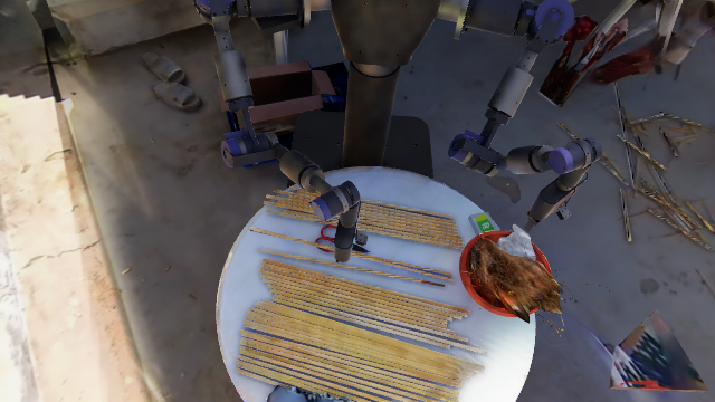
Between the red plastic tub at <495, 237> and the grey slipper at <175, 92>, which is further from where the shot was taken?
The grey slipper
The grey slipper at <175, 92> and the spot at <285, 381>: distance?
Around 6.1 feet
Tell me if the spot at <418, 158> is nearer to the camera than 10 feet. (Y/N)
Y
Find the depth of the spot at <400, 276>.
Around 4.9 feet
